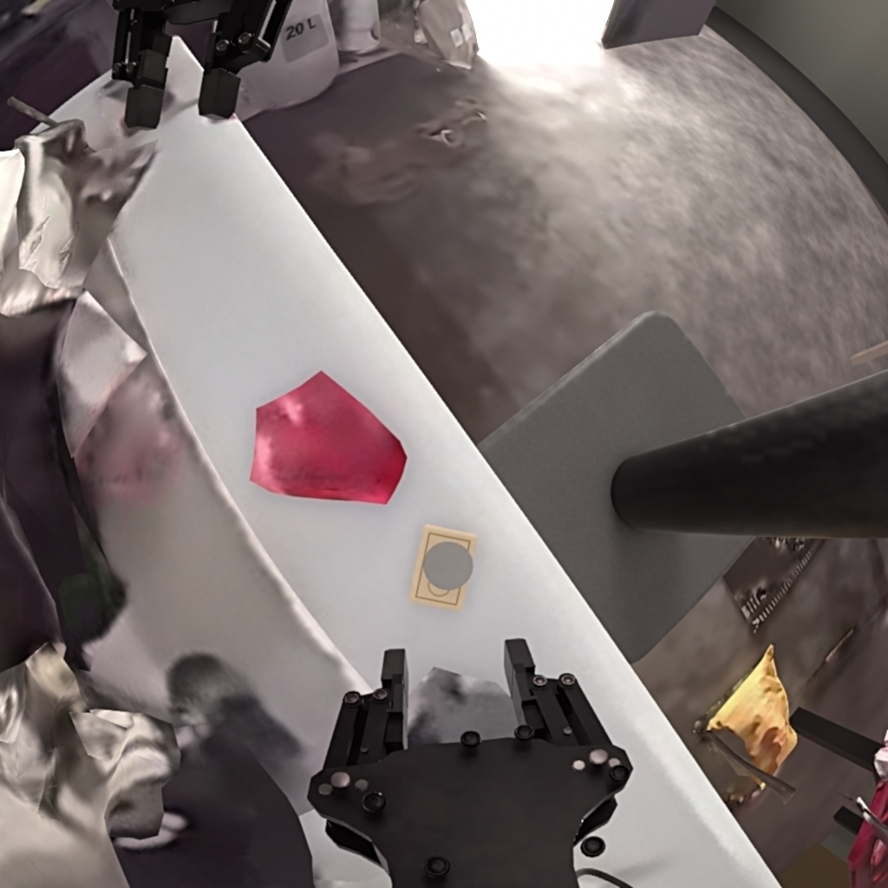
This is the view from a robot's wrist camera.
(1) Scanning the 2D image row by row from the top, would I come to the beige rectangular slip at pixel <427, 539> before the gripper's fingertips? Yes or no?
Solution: Yes.
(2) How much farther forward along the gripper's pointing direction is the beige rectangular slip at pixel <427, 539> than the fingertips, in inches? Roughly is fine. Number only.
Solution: 2
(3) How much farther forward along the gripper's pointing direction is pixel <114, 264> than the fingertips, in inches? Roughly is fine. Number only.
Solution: 5
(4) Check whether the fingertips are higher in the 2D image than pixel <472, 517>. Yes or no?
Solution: No.
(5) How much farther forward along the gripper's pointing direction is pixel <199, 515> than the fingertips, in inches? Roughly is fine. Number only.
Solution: 2
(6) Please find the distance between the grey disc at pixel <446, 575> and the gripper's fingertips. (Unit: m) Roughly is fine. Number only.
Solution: 0.04
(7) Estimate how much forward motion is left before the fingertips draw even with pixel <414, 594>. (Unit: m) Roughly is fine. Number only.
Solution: 0.04
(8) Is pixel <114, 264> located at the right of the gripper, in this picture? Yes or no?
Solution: No.
